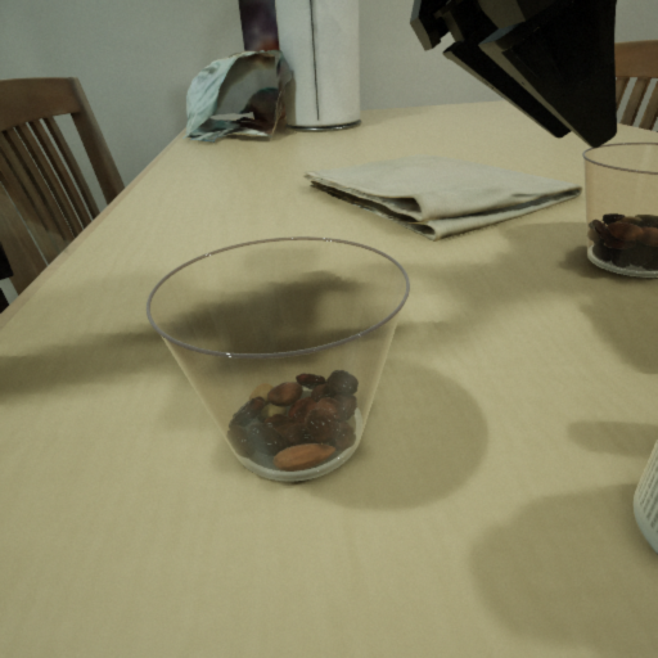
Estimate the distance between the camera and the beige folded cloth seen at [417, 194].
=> roughly 38.0 cm
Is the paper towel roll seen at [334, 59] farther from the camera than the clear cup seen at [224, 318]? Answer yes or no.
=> yes
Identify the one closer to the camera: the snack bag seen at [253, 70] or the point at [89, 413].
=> the point at [89, 413]
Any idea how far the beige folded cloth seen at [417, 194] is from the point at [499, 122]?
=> roughly 57.7 cm
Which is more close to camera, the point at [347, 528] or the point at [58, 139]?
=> the point at [347, 528]
